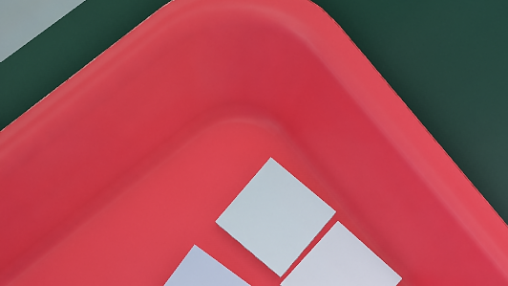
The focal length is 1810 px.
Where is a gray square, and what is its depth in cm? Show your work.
Location: (270, 230)
Opposite edges: (247, 250), (303, 184)
Apparent size = sqrt((303 - 247)**2 + (250 - 184)**2) = 87 px
Real size ~ 2.1 cm
Distance = focal length * real size / apparent size = 1810 * 2.1 / 87 = 43.7 cm
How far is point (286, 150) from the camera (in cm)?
44.7
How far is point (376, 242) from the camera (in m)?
0.442
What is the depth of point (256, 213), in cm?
44.2
